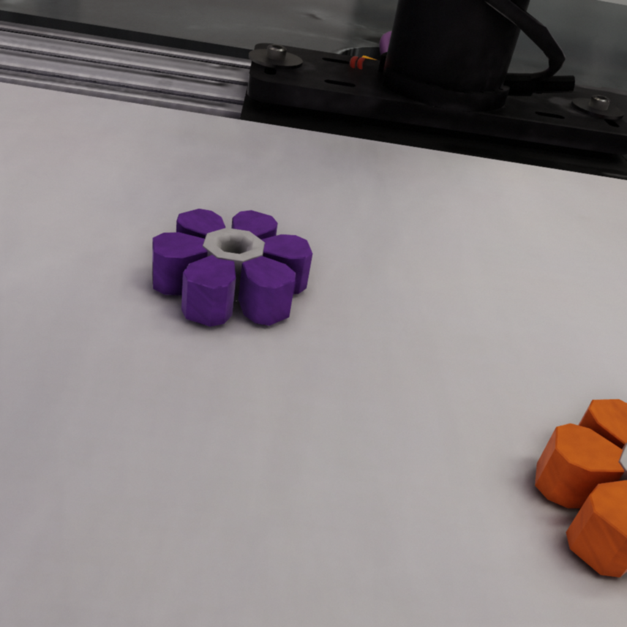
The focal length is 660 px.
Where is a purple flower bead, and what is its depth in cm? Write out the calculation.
Pixel: (269, 277)
Edge pixels: (152, 267), (310, 267)
Apparent span = 310 - 152 = 158 px
Actual span ≈ 4.5 cm
Distance = focal length · actual span / apparent span = 660 · 4.5 / 158 = 18.8 cm
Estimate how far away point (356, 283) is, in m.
0.207
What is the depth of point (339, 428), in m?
0.156
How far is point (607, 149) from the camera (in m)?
0.335
